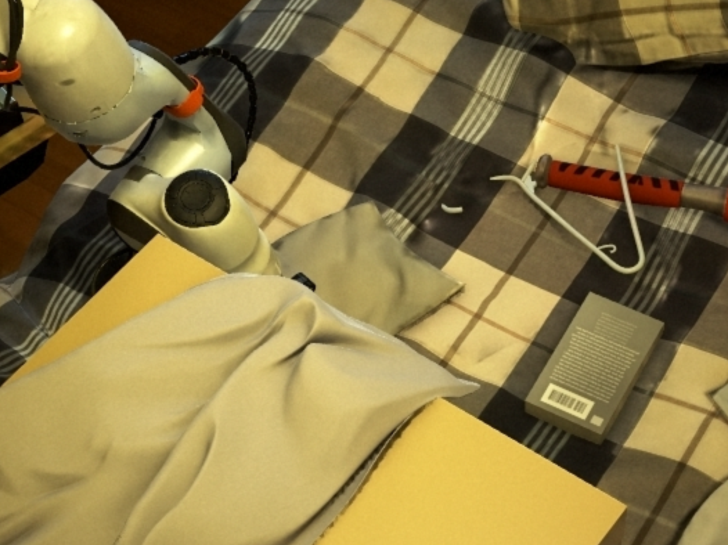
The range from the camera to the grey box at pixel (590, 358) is 2.27 meters.
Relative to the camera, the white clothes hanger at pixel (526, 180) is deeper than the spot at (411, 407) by 0.71 meters.
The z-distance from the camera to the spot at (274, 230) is 2.45 meters.
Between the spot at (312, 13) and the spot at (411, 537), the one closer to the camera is the spot at (411, 537).
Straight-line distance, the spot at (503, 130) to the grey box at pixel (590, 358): 0.39 meters.
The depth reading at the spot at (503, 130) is 2.52 meters.
